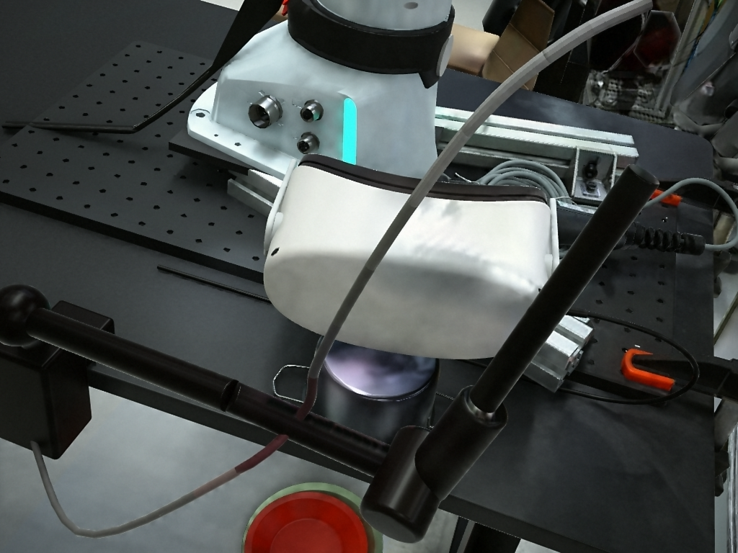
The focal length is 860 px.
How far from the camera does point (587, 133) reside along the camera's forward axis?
33.56 inches

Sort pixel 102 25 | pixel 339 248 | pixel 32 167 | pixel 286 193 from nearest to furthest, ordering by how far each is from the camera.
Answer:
pixel 339 248
pixel 286 193
pixel 32 167
pixel 102 25

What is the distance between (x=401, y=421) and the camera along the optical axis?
1.864ft

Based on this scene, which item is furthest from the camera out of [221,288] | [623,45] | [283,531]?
[623,45]

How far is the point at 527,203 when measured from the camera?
0.554 m

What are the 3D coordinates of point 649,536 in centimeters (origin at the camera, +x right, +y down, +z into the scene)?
(18.3, 17.0, 56.3)

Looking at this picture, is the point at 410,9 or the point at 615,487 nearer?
the point at 615,487

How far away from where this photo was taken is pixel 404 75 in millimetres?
676

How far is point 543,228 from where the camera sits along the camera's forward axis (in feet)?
1.812

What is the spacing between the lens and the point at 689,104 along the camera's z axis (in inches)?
68.35

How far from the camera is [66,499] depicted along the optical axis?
51.91 inches

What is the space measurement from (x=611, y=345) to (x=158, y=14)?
674 mm

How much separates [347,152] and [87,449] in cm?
90.6

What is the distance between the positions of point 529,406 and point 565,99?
2.061 m

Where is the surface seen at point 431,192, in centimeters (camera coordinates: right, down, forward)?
(3.9, -5.3, 54.2)

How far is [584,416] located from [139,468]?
3.062 feet

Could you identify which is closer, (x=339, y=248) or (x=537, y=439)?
(x=339, y=248)

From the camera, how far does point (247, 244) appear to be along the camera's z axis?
710 mm

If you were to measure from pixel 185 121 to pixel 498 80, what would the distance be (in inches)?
18.81

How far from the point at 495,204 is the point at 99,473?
3.373 ft

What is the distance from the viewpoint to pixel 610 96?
261.8 centimetres

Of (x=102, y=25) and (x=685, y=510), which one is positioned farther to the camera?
(x=102, y=25)

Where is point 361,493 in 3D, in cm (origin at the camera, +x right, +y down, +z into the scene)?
(-1.2, 35.3, 140.3)
